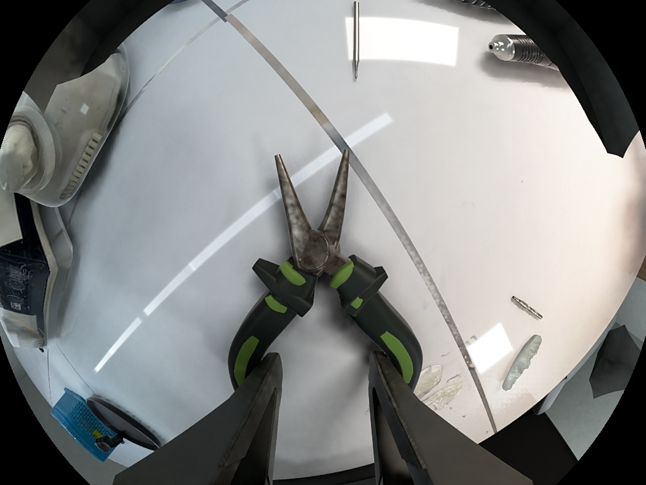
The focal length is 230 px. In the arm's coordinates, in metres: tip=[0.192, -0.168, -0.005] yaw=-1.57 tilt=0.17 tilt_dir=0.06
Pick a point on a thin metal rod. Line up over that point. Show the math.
Thin metal rod: pixel (355, 35)
Where the gripper would land: (325, 351)
Error right in the picture: about 0.013 m
Error up in the picture: about 0.132 m
Picture right, in the arm's axes = (cos(yaw), sin(yaw)) = (cos(-1.57), sin(-1.57)) = (0.001, -1.000)
Picture up, in the arm's axes = (-sin(yaw), cos(yaw)) = (1.000, 0.001)
Move = error right * picture right + error up * picture up = 0.013 * (0.001, -1.000) + 0.132 * (1.000, 0.001) = (0.132, -0.013) m
Target = tip + move = (0.192, -0.168) + (0.132, -0.013) = (0.324, -0.181) m
Distance to move = sqrt(0.132^2 + (-0.013)^2) = 0.133 m
Lined up before the move (within 0.02 m)? 0.133 >= 0.02, so no
